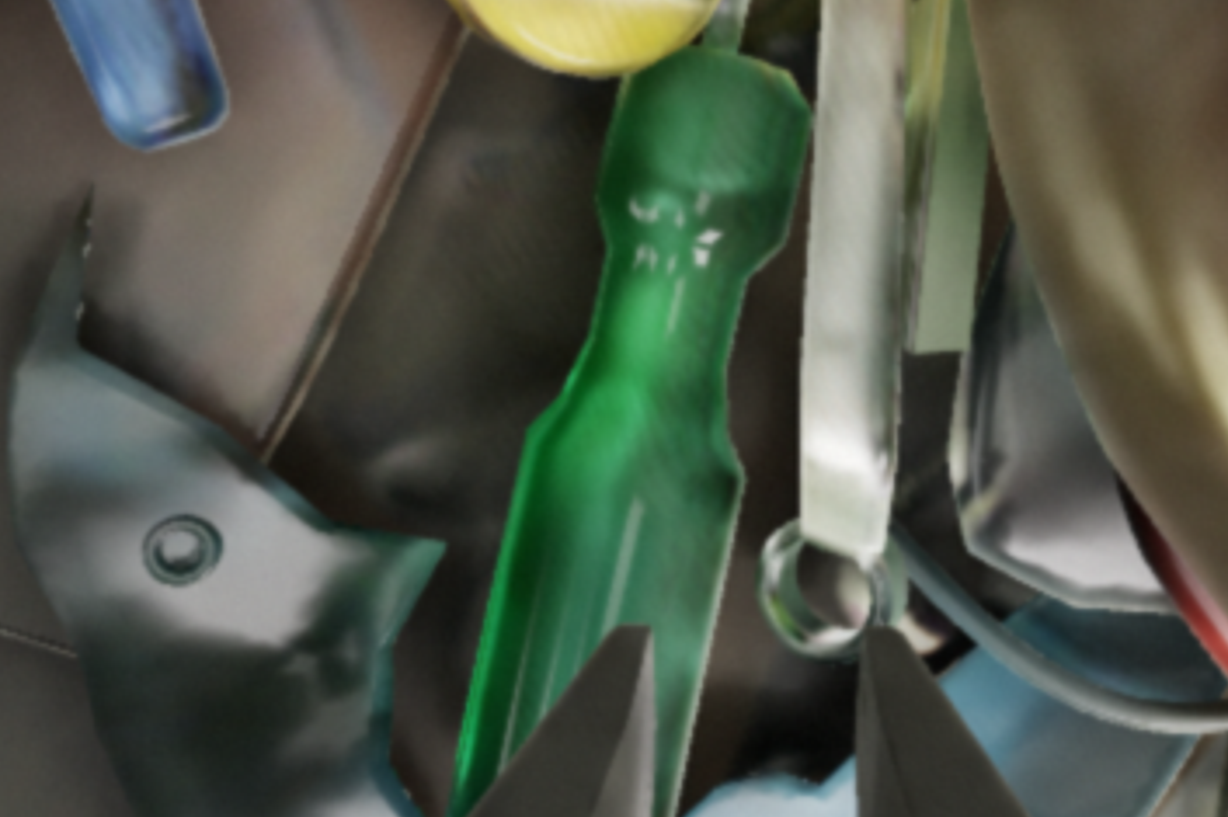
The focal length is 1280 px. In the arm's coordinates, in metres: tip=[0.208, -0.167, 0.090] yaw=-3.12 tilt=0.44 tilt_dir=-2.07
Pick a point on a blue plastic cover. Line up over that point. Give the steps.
Blue plastic cover: at (189, 651)
Where the gripper would land: (682, 544)
Error right in the picture ~ -0.056 m
Error up in the picture ~ -0.015 m
Picture right, in the arm's axes = (cos(yaw), sin(yaw)) = (cos(-3.12), sin(-3.12)) = (-1.000, -0.022)
Picture up, in the arm's axes = (-sin(yaw), cos(yaw)) = (0.022, -1.000)
Move = error right * picture right + error up * picture up = -0.056 * (-1.000, -0.022) + (-0.015) * (0.022, -1.000) = (0.056, 0.016) m
Goal = tip + move = (0.208, -0.167) + (0.056, 0.016) = (0.264, -0.151) m
Distance to move = sqrt(0.056**2 + 0.016**2) = 0.058 m
Already lined up (within 0.02 m)? 0.058 >= 0.02, so no
